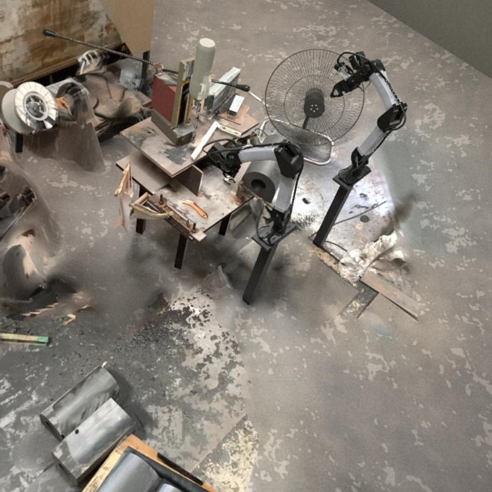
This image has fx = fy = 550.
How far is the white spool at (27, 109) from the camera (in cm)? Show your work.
Physical size ≈ 28.5 cm
Edge pixels: (5, 121), (53, 97)
Size in the image = √((53 - 5)² + (121 - 97)²) = 54 px
Distance = focal length × physical size / size in the image = 550 × 28.5 / 54 = 290.3 cm
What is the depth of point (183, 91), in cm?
229.9
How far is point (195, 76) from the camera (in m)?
2.14
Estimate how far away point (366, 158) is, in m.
2.62
